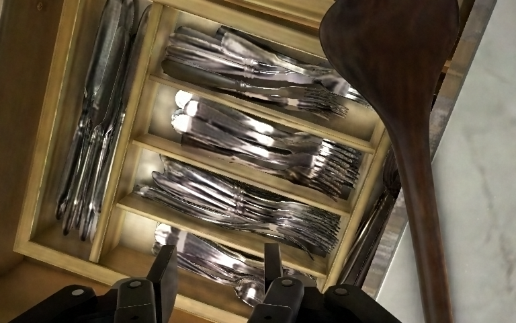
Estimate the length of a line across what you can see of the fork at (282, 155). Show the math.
Actual span ~ 17.9 cm
Opposite edges: (173, 121), (345, 175)
Apparent span = sqrt((345 - 173)**2 + (175 - 121)**2) = 180 px
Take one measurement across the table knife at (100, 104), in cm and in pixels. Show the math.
Actual span ~ 22.7 cm
Opposite edges: (64, 235), (123, 25)
Apparent span = sqrt((123 - 64)**2 + (235 - 25)**2) = 218 px
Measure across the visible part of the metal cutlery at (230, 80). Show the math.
Actual span ~ 17.2 cm
Opposite edges: (162, 68), (336, 101)
Apparent span = sqrt((336 - 162)**2 + (101 - 68)**2) = 177 px
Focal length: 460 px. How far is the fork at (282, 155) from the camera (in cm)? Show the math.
Depth = focal length * actual span / apparent span = 460 * 17.9 / 180 = 45.7 cm
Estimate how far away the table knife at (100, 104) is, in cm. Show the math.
Depth = focal length * actual span / apparent span = 460 * 22.7 / 218 = 47.9 cm
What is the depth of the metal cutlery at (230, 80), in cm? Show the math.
Depth = focal length * actual span / apparent span = 460 * 17.2 / 177 = 44.7 cm
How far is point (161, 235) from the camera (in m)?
0.49
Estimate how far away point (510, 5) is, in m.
0.25
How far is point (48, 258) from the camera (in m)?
0.47
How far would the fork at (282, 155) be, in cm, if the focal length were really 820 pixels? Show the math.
Depth = focal length * actual span / apparent span = 820 * 17.9 / 180 = 81.5 cm
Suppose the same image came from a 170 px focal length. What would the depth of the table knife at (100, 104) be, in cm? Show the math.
Depth = focal length * actual span / apparent span = 170 * 22.7 / 218 = 17.7 cm
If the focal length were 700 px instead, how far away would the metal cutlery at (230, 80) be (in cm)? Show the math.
Depth = focal length * actual span / apparent span = 700 * 17.2 / 177 = 68.0 cm
